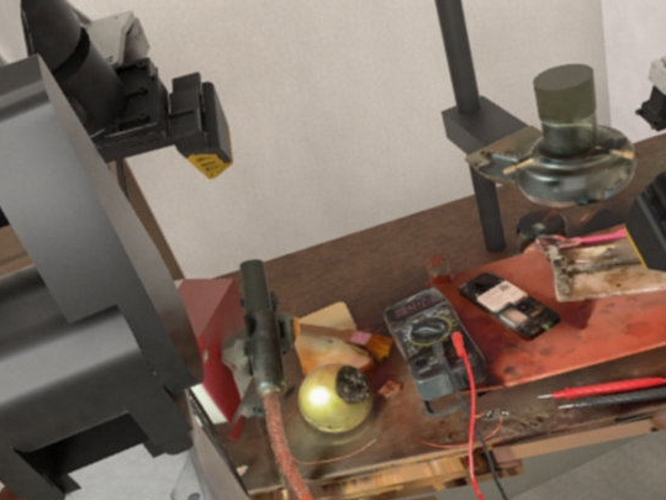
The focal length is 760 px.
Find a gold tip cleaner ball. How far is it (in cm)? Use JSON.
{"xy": [349, 400], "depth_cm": 71.3}
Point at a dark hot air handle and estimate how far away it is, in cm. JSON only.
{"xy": [275, 380], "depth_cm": 70.9}
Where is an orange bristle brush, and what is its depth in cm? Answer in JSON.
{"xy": [380, 343], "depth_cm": 81.7}
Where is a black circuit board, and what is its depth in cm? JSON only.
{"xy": [505, 299], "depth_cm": 78.8}
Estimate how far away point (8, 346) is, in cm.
24.3
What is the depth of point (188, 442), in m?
0.287
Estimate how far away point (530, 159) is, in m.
0.659
